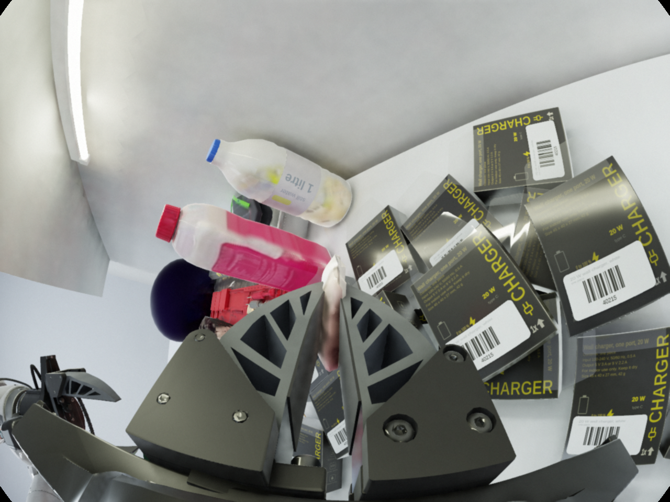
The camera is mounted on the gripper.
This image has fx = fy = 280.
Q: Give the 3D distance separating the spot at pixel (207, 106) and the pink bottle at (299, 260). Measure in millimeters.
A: 224mm
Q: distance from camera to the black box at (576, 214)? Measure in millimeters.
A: 125mm
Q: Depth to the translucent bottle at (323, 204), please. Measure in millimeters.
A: 375mm
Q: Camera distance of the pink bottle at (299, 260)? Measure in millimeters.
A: 344mm
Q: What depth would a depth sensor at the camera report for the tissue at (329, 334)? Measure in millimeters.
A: 97mm
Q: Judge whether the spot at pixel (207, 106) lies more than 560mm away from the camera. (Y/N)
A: N
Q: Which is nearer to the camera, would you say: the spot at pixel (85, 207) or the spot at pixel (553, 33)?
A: the spot at pixel (553, 33)
